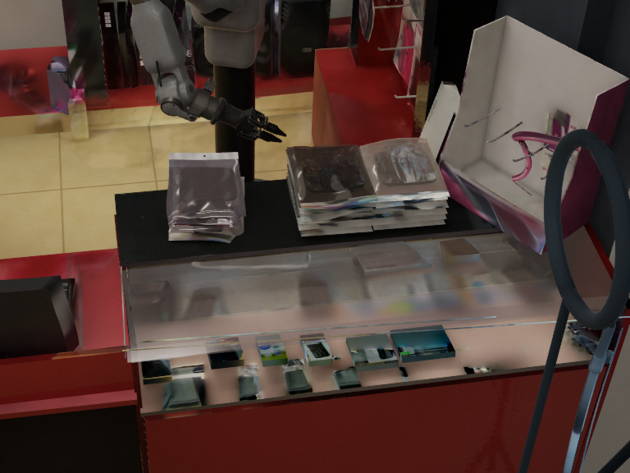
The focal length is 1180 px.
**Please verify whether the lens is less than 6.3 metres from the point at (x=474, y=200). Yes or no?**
yes

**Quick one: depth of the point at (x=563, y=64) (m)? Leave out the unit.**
2.82

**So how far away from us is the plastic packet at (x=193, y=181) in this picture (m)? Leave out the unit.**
2.97

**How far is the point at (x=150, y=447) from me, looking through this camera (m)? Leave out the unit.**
2.86

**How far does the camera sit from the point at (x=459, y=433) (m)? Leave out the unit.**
3.05

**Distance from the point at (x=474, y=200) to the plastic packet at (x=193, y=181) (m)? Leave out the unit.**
0.72

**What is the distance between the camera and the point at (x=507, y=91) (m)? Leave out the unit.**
3.00

